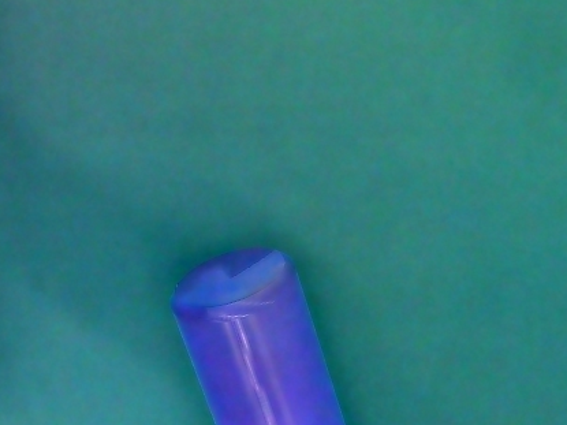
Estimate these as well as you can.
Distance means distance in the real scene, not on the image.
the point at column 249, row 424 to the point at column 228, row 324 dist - 1.6 cm
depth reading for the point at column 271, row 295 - 12.2 cm
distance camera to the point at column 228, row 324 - 12.1 cm
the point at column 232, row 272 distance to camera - 13.0 cm
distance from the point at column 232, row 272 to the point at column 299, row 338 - 1.3 cm
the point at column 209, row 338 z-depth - 12.3 cm
